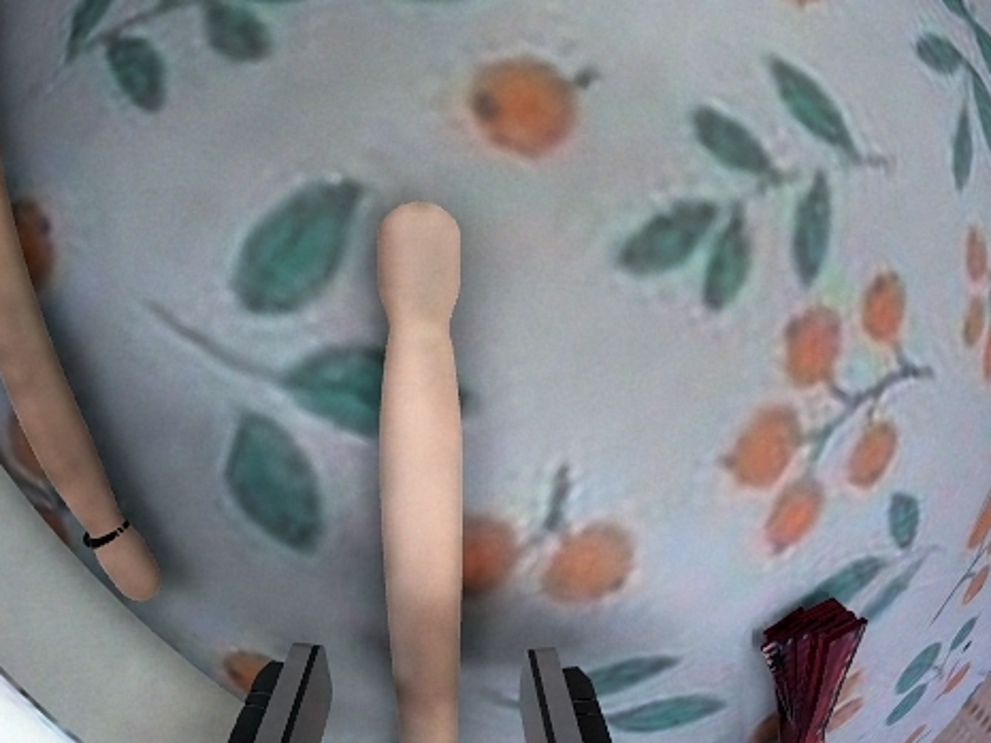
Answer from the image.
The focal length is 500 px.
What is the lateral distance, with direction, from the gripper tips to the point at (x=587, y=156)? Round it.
3cm right to line up with the point at (x=587, y=156).

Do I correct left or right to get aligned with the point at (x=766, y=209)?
Right!

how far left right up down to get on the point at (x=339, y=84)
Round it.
You'd go 2cm left and 13cm up.

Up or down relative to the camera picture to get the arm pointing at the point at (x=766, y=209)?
Shift up.

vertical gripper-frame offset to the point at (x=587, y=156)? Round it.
Estimate: 12cm up.

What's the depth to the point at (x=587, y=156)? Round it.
It's 9cm away.

